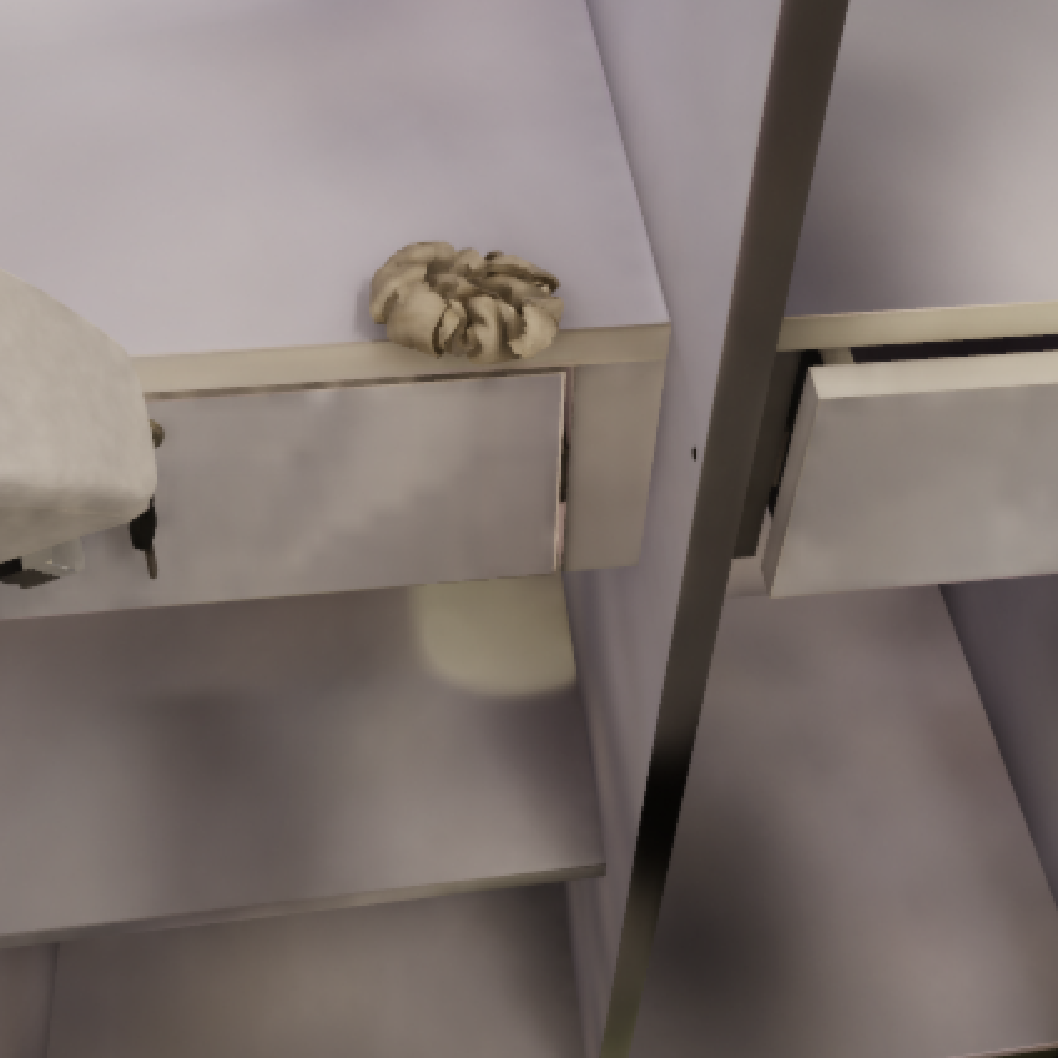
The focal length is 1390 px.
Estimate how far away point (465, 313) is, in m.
0.612
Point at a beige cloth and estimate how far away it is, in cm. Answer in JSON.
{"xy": [492, 295], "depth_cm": 62.3}
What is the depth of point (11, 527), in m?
0.273
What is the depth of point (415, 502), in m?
0.727
